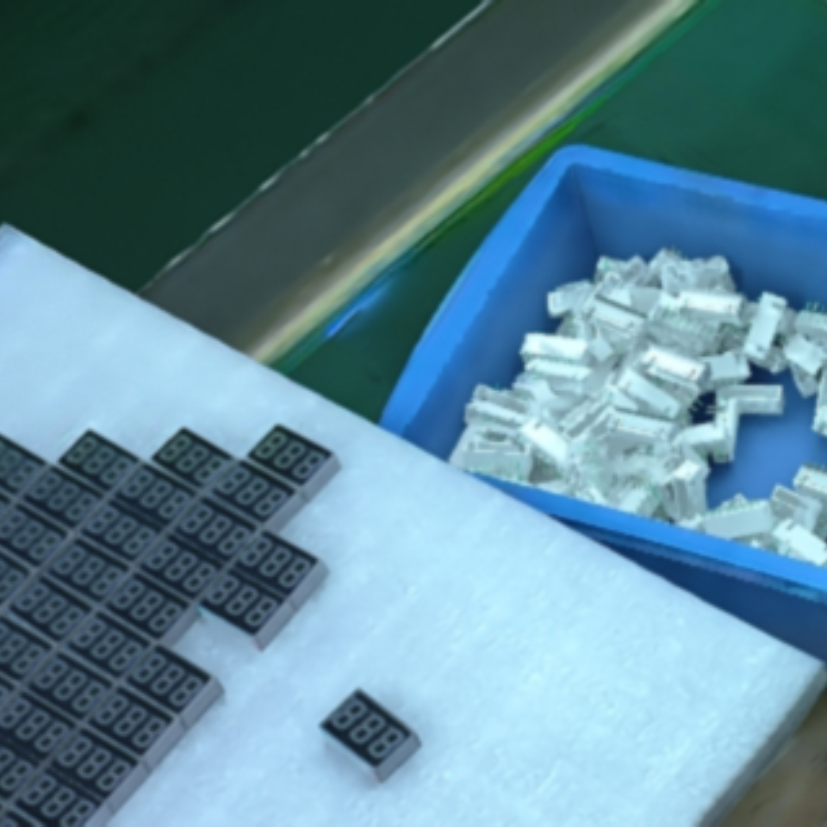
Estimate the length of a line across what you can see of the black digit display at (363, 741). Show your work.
Physical span ≈ 1.6 cm
Opposite edges: (350, 759), (388, 711)
Span in the image = √((388 − 350)² + (759 − 711)²) = 61 px
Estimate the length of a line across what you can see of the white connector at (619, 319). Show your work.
Physical span ≈ 2.1 cm
Opposite edges: (587, 307), (648, 330)
Span in the image = √((648 − 587)² + (330 − 307)²) = 65 px
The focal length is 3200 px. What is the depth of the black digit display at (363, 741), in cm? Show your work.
Distance from the camera = focal length × physical span ÷ span in the image = 3200 × 1.6 ÷ 61 = 83.9 cm
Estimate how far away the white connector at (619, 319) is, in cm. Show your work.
Distance from the camera = focal length × physical span ÷ span in the image = 3200 × 2.1 ÷ 65 = 103.4 cm
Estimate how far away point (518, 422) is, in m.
0.953
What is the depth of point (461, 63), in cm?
105.2
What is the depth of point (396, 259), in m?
1.060
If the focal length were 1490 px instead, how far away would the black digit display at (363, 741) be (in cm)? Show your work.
Distance from the camera = focal length × physical span ÷ span in the image = 1490 × 1.6 ÷ 61 = 39.1 cm
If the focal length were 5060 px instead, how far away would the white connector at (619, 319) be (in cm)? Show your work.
Distance from the camera = focal length × physical span ÷ span in the image = 5060 × 2.1 ÷ 65 = 163.5 cm
